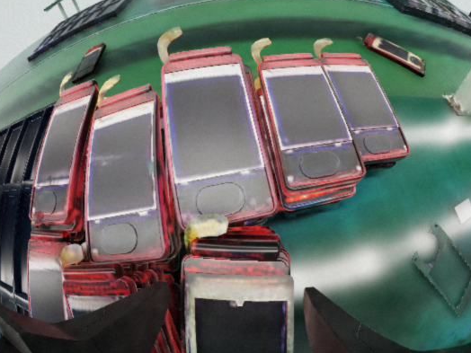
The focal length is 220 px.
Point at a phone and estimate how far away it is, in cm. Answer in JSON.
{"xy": [209, 126], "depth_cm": 11.9}
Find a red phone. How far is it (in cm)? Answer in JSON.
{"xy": [373, 46], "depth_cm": 28.3}
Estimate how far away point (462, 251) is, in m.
0.147
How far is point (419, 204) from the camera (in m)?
0.175
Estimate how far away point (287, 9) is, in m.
0.361
